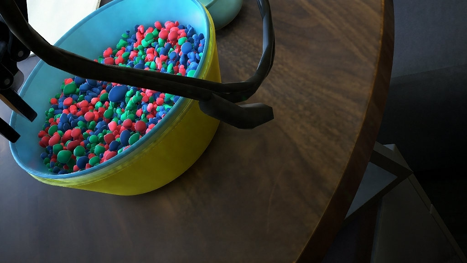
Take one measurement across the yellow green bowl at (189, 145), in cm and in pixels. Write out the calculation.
Physical size ≈ 11.2 cm
Edge pixels: (75, 188), (218, 123)
Size in the image = √((218 − 75)² + (188 − 123)²) = 157 px
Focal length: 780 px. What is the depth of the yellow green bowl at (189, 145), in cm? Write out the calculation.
Depth = focal length × physical size ÷ size in the image = 780 × 11.2 ÷ 157 = 55.6 cm
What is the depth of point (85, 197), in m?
0.617
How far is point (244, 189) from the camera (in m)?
0.537
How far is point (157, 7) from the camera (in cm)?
61.2
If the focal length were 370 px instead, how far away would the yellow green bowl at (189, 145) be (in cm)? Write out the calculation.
Depth = focal length × physical size ÷ size in the image = 370 × 11.2 ÷ 157 = 26.4 cm
